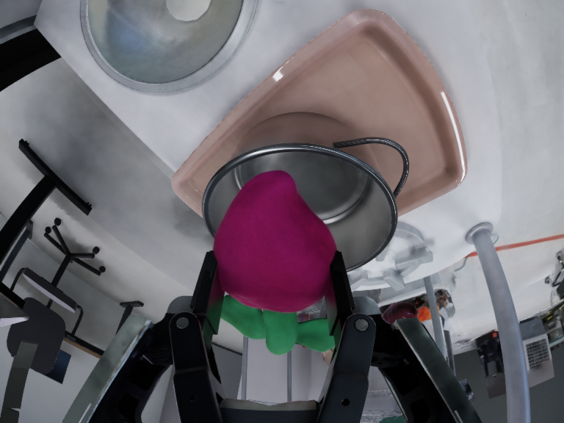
I need to know if the pink plush toy @ column 264, row 288 is closer than 0.05 metres to the camera.
A: Yes
B: No
B
i need the depth for pixel column 122, row 23
A: 0.216 metres
B: 0.153 metres
B
Let me check the distance from the pink plush toy @ column 264, row 288 to pixel column 248, row 89.
A: 0.318 metres
B: 1.525 metres
C: 0.145 metres
D: 0.696 metres
C
How much further away from here is pixel column 494, row 202 than pixel column 297, row 1?
A: 0.091 metres
B: 0.055 metres
A
Is pixel column 248, row 89 in front of pixel column 317, row 78, as seen from the camera?
A: No
B: Yes
A
What's the straight distance from pixel column 122, row 23 over to pixel column 377, row 59?
A: 0.230 metres
B: 0.488 metres
A
how about pixel column 90, row 385, is it farther than 0.03 metres from the camera
A: No
B: Yes
B
Give me the depth of pixel column 377, row 59.
A: 0.254 metres
B: 0.120 metres
B
